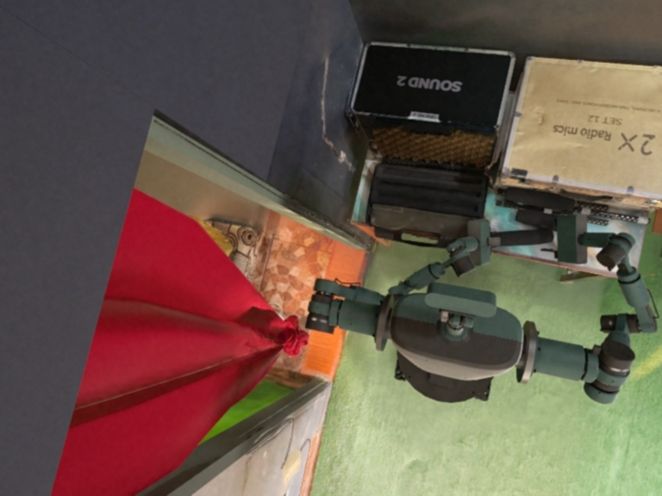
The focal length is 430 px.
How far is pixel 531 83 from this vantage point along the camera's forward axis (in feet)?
4.468

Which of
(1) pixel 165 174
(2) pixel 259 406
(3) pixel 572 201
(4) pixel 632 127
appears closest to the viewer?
(4) pixel 632 127

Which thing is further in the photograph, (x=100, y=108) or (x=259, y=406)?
(x=259, y=406)

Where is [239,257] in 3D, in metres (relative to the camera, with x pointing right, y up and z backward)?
(-0.498, -0.054, -2.338)

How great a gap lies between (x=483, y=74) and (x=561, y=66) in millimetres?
233

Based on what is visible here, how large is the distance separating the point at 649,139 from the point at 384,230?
853mm

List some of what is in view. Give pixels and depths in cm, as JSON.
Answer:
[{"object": "black foam microphone", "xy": [507, 239], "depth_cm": 151.1}]

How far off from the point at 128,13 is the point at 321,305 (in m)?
0.878

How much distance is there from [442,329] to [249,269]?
1.535m

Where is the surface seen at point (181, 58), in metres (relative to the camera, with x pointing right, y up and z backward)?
(-0.242, 0.306, -0.697)

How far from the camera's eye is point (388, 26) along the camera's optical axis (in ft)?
4.657

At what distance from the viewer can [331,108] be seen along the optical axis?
1.394 metres

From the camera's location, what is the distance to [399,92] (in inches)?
57.41

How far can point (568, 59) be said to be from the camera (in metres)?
1.369

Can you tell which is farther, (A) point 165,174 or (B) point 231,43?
(A) point 165,174

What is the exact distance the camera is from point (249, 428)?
1544mm

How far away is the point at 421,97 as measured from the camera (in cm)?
143.5

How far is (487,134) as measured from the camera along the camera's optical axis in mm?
1331
